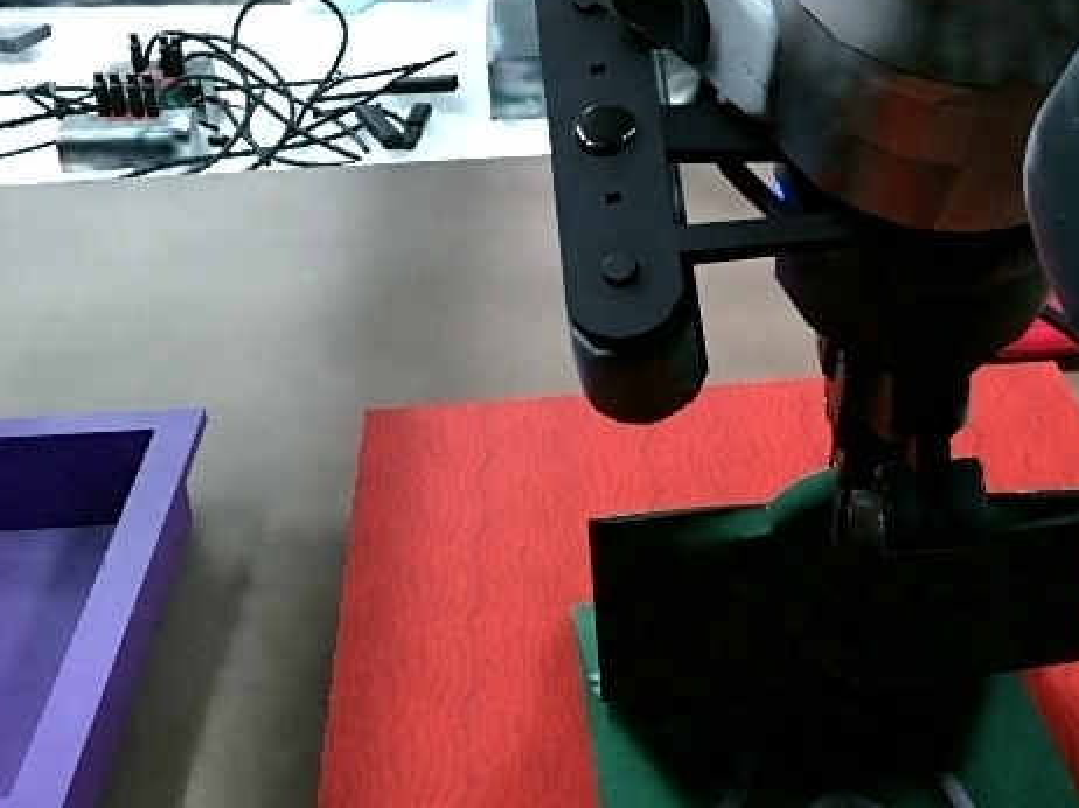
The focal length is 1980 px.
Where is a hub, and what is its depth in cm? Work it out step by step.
Position in the image: (115, 148)
Edge pixels: (60, 121), (198, 121)
Apparent size = 198 - 60 = 138 px
Actual size ≈ 10.7 cm
Depth = focal length × actual size / apparent size = 1980 × 10.7 / 138 = 153.5 cm
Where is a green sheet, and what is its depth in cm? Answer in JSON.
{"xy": [888, 680], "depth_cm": 69.1}
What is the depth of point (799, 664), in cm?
66.8
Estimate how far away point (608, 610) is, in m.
0.638
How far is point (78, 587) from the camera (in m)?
1.004
